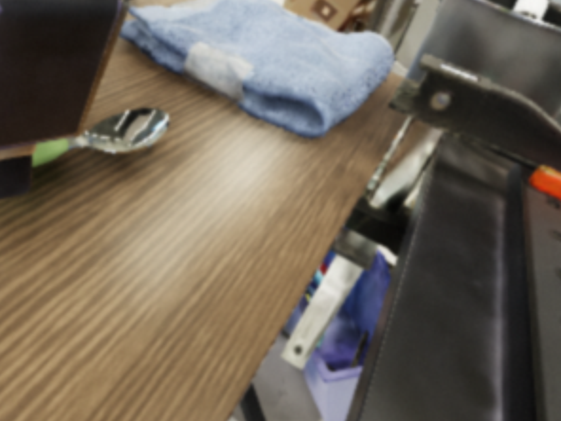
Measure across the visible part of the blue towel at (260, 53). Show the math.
Actual size: about 16.3 cm
Edge pixels: (145, 7), (367, 97)
Apparent size = sqrt((367 - 145)^2 + (97 - 7)^2) = 240 px
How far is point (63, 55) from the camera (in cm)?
11.5
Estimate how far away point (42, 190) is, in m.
0.20
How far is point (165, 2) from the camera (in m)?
0.43
